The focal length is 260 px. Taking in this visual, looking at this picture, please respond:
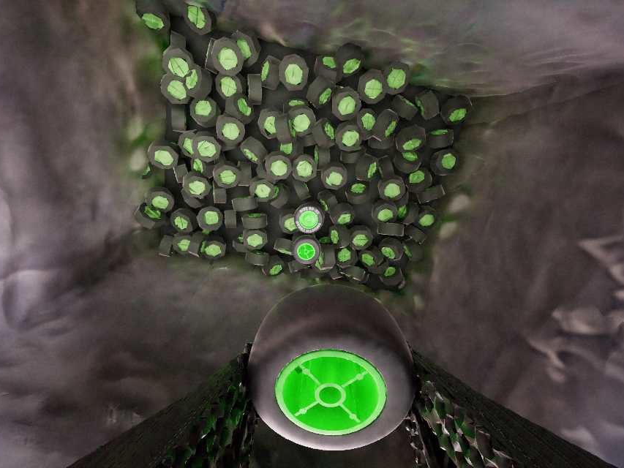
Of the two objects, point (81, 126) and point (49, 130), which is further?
point (81, 126)

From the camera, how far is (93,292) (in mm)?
365

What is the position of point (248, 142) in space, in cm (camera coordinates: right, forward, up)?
(-11.1, 43.8, 15.8)

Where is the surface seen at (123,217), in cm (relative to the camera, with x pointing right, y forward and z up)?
(-33.5, 44.5, 2.9)

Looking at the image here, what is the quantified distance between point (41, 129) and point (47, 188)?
0.214 ft

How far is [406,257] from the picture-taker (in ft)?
1.917

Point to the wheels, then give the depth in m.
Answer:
[232, 83], 0.420 m

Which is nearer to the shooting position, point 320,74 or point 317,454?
point 317,454

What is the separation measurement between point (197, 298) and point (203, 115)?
30.9 cm

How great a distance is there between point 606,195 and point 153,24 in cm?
61.5

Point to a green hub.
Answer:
(306, 391)

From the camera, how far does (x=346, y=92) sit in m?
0.407

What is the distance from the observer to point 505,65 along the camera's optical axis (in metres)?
0.314

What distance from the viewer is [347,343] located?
2.63 inches

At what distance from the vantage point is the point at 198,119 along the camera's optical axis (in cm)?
43.0

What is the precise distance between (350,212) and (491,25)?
30.4cm

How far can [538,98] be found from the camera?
1.151 feet

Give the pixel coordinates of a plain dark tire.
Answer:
(354, 332)

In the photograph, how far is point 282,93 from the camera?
0.468m

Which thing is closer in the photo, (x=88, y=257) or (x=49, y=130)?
(x=49, y=130)
